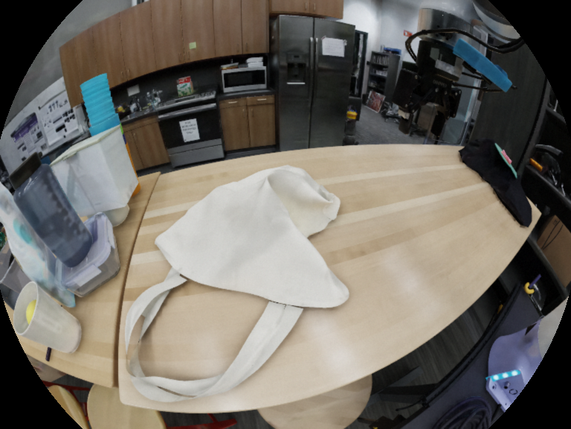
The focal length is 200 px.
the cream cloth tote bag at pixel (225, 227) camera depth:
31.1 cm
estimated depth of the spot at pixel (404, 404):
68.6 cm
the dark translucent container at pixel (59, 224)/the white box at pixel (92, 173) closer to camera:
the dark translucent container
